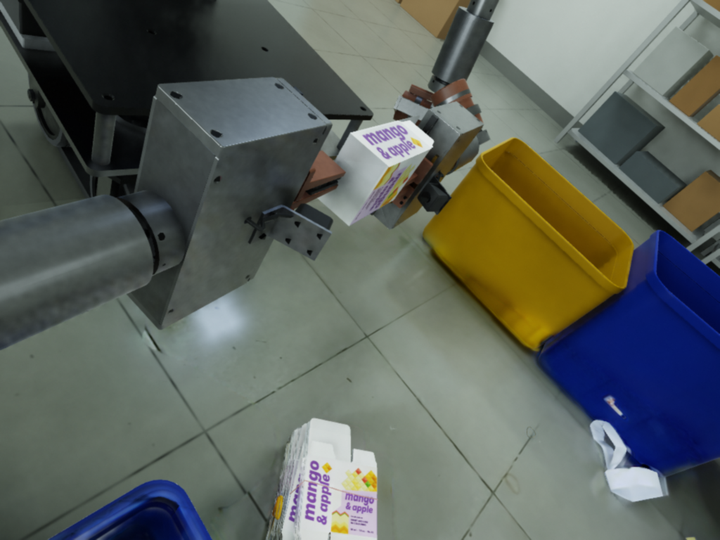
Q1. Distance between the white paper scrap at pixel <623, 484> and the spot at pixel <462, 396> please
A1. approx. 17.4 inches

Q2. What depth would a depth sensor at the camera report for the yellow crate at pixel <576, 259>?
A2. approx. 42.4 inches

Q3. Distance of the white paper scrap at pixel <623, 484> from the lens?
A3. approx. 40.8 inches

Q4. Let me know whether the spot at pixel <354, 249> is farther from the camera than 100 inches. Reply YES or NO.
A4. NO

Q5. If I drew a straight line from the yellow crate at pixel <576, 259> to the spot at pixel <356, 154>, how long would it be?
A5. approx. 35.6 inches

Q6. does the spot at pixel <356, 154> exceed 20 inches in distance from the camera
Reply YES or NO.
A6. NO

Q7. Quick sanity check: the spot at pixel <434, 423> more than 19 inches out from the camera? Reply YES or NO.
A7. YES

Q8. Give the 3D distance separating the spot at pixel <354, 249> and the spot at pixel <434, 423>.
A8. approx. 18.7 inches

